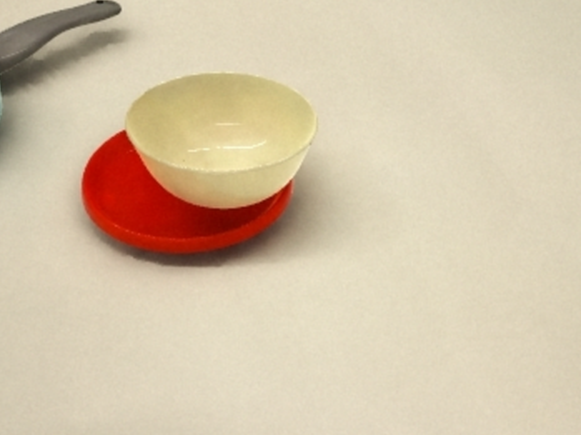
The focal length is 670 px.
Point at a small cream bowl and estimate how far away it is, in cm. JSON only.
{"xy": [258, 149], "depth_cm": 32.1}
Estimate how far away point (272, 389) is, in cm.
23.3
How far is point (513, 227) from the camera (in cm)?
31.6
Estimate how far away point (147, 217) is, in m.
0.292
